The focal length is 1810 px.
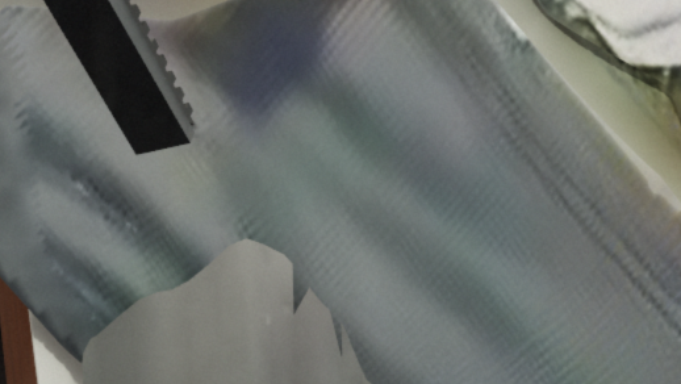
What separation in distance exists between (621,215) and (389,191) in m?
0.123

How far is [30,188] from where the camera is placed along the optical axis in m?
0.830

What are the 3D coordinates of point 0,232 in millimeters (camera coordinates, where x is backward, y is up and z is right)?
(-817, -18, -154)

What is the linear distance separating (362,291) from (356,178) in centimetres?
7.1

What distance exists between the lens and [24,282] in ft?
2.637

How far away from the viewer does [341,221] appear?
79.6 centimetres

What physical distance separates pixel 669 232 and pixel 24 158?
1.018 feet

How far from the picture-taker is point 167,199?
0.818 m

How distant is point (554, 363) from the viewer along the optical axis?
78.7 centimetres

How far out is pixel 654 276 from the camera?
2.782 feet

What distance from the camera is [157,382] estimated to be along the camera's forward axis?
73.5 centimetres

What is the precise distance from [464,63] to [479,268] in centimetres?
14.8

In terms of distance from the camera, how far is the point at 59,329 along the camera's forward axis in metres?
0.793

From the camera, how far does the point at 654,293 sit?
839 millimetres

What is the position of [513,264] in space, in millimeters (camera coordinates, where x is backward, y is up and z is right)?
(-817, -33, 78)

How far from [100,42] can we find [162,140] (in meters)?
0.025

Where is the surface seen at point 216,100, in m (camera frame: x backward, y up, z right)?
(-0.870, 0.044, -0.060)
